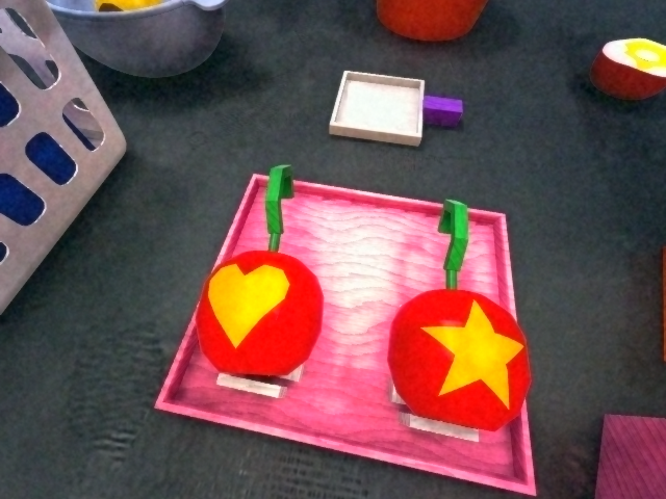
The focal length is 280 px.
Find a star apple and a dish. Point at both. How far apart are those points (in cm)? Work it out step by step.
Star apple: at (484, 350), depth ≈ 8.2 cm
Dish: at (376, 112), depth ≈ 20.8 cm
Offset across the image ≈ 13.1 cm
Depth offset = 20.8 - 8.2 = 12.6 cm
Straight-line distance = sqrt(offset across the image^2 + depth offset^2) = sqrt(13.1^2 + 12.6^2) = 18.2 cm
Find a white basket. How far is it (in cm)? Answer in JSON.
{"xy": [70, 203], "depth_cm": 15.1}
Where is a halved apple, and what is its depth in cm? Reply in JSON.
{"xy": [628, 78], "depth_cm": 20.4}
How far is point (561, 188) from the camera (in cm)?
18.1
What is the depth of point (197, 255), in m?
0.156
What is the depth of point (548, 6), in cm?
29.5
